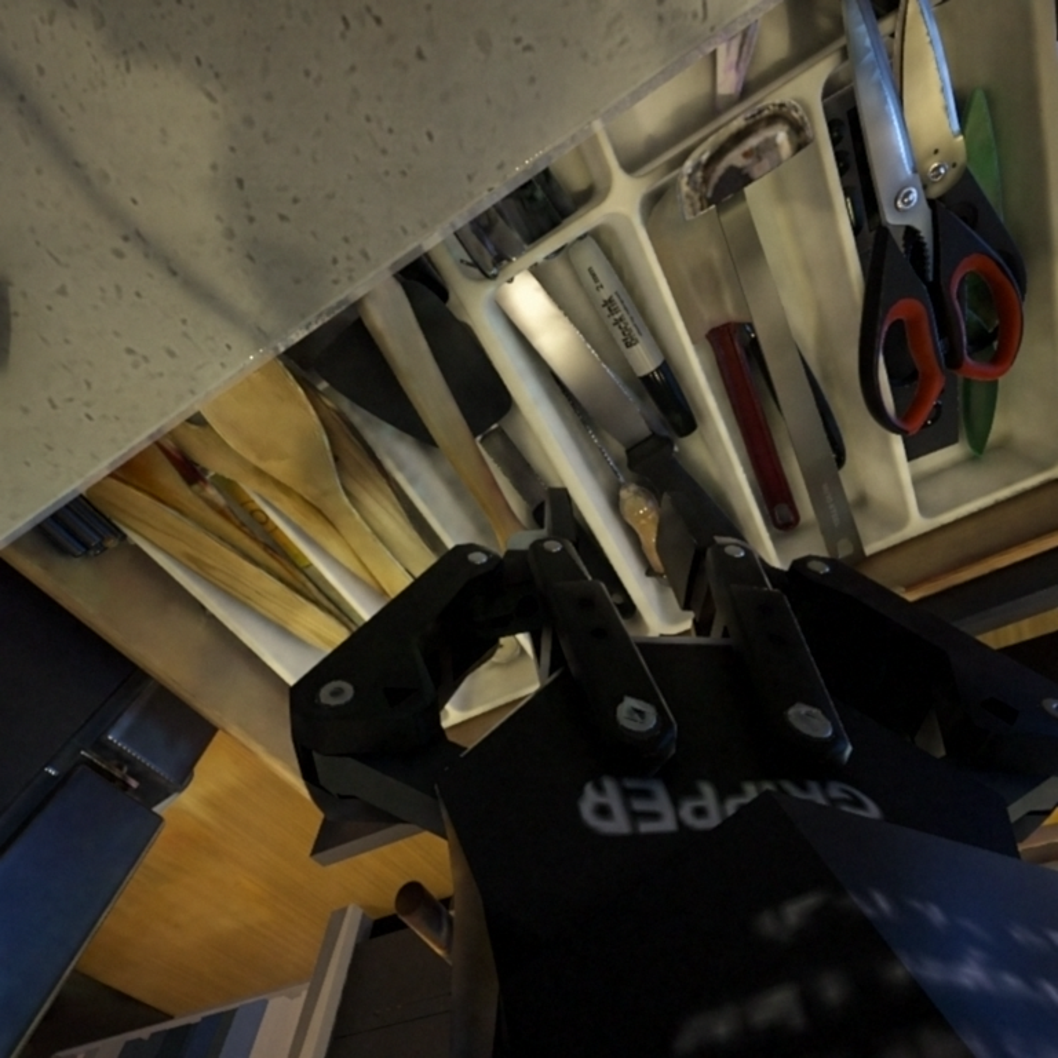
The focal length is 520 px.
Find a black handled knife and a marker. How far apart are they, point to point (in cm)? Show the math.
Black handled knife: at (547, 317), depth: about 31.1 cm
Marker: at (657, 374), depth: about 32.6 cm
Offset across the image: about 7.6 cm
Depth offset = 32.6 - 31.1 = 1.5 cm
Total distance = sqrt(offset across the image^2 + depth offset^2) = sqrt(7.6^2 + 1.5^2) = 7.7 cm
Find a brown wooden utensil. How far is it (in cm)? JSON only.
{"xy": [186, 482], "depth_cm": 32.7}
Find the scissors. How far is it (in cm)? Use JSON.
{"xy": [894, 174], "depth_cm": 24.8}
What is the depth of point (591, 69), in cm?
15.1
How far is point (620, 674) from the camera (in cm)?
8.4
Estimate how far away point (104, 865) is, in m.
0.335
